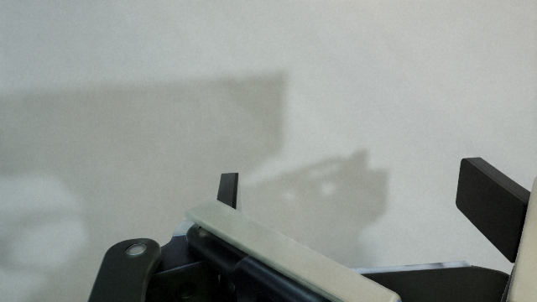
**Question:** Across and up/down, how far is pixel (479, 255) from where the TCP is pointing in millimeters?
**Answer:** right: 108 millimetres; down: 86 millimetres

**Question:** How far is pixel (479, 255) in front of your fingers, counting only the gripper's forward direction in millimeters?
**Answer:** 58 millimetres

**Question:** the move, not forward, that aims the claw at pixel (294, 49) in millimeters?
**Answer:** left: 15 millimetres; up: 44 millimetres

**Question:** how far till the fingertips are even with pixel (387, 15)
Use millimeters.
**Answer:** 61 millimetres

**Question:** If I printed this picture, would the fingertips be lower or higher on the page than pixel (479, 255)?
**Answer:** higher

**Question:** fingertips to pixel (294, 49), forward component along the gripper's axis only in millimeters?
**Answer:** 60 millimetres

